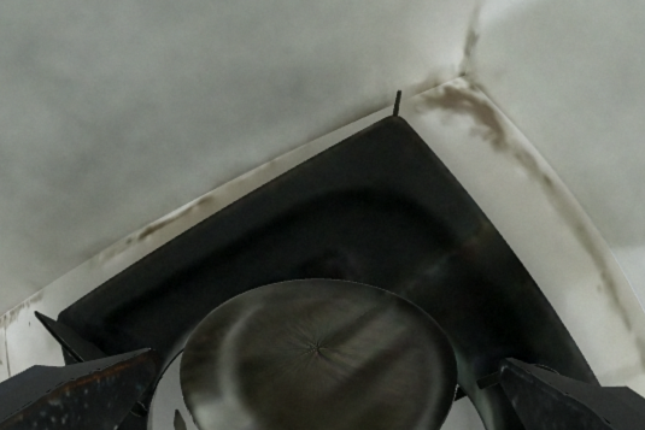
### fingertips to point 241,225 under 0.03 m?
No.

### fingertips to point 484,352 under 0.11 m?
Yes.

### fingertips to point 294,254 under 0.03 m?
No.

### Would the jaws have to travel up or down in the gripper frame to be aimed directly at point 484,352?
Down.

